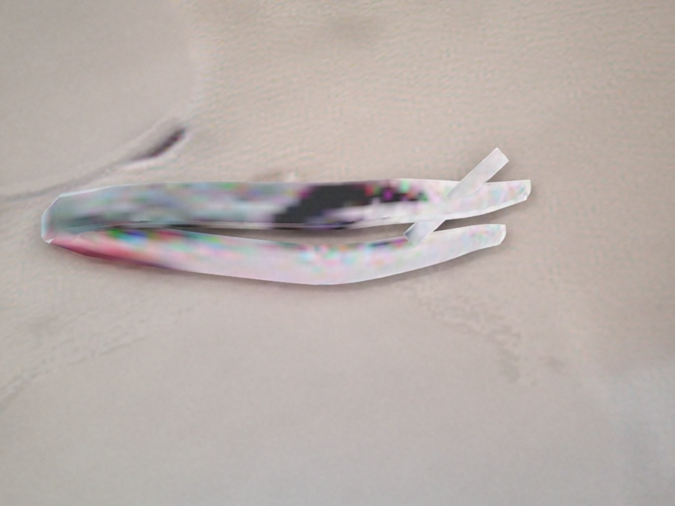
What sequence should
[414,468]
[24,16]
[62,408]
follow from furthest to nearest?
[24,16]
[62,408]
[414,468]

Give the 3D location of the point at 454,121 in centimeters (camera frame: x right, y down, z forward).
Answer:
(2.7, -3.0, 57.6)

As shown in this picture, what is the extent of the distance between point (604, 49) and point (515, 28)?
0.084 ft

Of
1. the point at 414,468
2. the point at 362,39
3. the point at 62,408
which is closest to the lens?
the point at 414,468

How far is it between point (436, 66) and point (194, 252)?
81mm

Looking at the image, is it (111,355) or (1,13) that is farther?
(1,13)

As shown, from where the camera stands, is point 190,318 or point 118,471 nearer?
point 118,471

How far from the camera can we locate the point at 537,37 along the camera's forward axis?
1.953 ft

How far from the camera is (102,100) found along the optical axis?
0.615 meters

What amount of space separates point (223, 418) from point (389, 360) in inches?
1.43

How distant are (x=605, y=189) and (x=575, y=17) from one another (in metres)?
0.069

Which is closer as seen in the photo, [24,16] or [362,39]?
[362,39]

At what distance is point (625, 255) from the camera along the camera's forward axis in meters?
0.526

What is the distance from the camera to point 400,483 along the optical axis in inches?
19.16

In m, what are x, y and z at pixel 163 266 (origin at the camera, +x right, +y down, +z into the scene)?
(-0.038, 0.003, 0.553)

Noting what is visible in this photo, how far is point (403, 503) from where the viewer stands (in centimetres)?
48.2

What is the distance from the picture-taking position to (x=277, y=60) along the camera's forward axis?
612 millimetres

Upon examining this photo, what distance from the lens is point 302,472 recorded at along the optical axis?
1.625 feet

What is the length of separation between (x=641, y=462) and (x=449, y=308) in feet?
0.214

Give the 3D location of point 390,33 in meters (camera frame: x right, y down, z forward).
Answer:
(0.013, -0.054, 0.611)

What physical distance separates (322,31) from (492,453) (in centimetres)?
16.4

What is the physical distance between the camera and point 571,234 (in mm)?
535

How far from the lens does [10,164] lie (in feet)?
1.976
